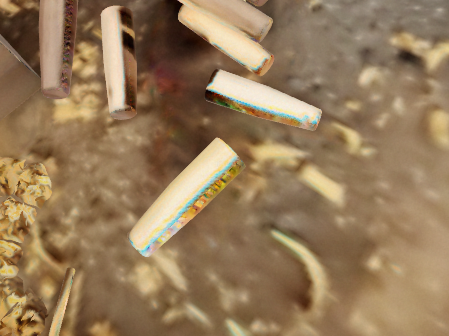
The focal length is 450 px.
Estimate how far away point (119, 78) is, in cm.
56.8
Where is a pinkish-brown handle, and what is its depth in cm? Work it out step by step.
Location: (58, 58)
Edge pixels: (39, 27), (75, 29)
Size in the image = √((75 - 39)² + (29 - 27)²) = 36 px
True size ≈ 4.6 cm
Depth = focal length · true size / size in the image = 450 · 4.6 / 36 = 57.5 cm
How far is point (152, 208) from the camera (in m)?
0.50
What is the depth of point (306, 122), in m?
0.55
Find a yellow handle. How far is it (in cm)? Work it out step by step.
Location: (218, 171)
Edge pixels: (135, 248), (232, 150)
Size in the image = √((232 - 135)² + (248 - 150)²) = 138 px
True size ≈ 15.1 cm
Depth = focal length · true size / size in the image = 450 · 15.1 / 138 = 49.2 cm
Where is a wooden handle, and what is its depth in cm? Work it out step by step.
Location: (113, 41)
Edge pixels: (116, 6), (124, 118)
Size in the image = √((124 - 116)² + (118 - 6)²) = 112 px
True size ≈ 15.5 cm
Depth = focal length · true size / size in the image = 450 · 15.5 / 112 = 62.3 cm
